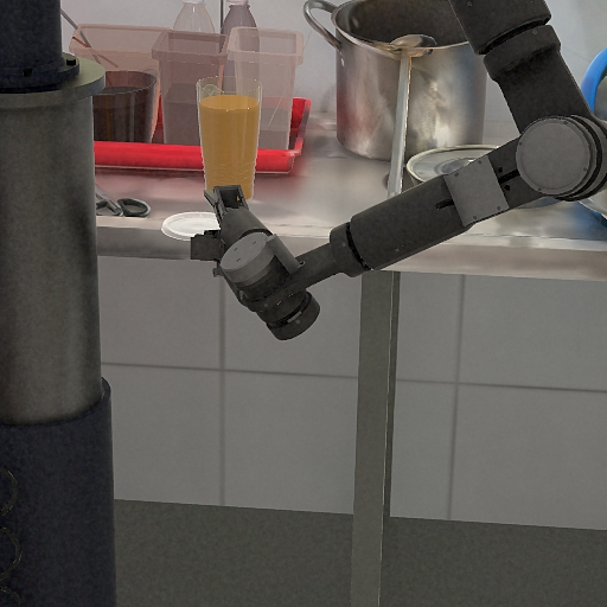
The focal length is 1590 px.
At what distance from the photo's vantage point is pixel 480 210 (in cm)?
148.9

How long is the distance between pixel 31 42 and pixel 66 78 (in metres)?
0.052

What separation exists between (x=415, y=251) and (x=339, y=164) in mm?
817

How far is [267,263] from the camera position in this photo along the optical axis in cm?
156.1

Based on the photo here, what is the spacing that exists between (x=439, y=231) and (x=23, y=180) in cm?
42.3

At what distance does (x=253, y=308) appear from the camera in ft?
5.199

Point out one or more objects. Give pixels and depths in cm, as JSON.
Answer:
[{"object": "steel ladle", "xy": [396, 158], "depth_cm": 214.2}]

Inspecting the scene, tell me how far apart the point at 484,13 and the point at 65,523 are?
2.329ft

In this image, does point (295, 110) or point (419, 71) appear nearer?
point (419, 71)

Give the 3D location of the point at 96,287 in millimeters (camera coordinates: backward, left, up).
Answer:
(-1708, 222, 17)

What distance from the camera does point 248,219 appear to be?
1758mm

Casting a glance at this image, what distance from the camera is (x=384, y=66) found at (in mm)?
2270

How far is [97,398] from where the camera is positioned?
68.74 inches

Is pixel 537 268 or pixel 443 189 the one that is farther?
pixel 537 268

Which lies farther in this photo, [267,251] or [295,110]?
[295,110]

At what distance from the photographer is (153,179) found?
223.5 centimetres

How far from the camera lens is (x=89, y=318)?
5.567 feet

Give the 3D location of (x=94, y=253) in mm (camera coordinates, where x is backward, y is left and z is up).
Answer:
(-1689, 222, 54)
